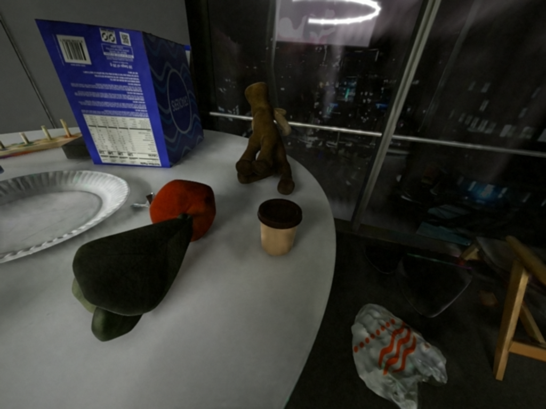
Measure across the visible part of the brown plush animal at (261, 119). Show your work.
Physical size ≈ 18.1 cm
Opposite edges: (259, 82), (265, 178)
Size in the image = √((265 - 259)² + (178 - 82)²) = 96 px
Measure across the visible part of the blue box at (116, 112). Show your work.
Physical size ≈ 24.2 cm
Opposite edges: (114, 165), (121, 28)
Size in the image = √((121 - 114)² + (165 - 28)²) = 137 px
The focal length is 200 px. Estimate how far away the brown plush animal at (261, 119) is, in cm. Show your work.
Distance = focal length · physical size / size in the image = 200 · 18.1 / 96 = 37.7 cm
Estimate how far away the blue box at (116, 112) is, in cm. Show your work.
Distance = focal length · physical size / size in the image = 200 · 24.2 / 137 = 35.3 cm
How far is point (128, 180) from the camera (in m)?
0.383
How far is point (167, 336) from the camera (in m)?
0.168
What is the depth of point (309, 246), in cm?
26.5
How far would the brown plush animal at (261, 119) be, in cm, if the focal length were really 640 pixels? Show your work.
Distance = focal length · physical size / size in the image = 640 · 18.1 / 96 = 120.7 cm
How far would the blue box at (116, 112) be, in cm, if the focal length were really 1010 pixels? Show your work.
Distance = focal length · physical size / size in the image = 1010 · 24.2 / 137 = 178.4 cm
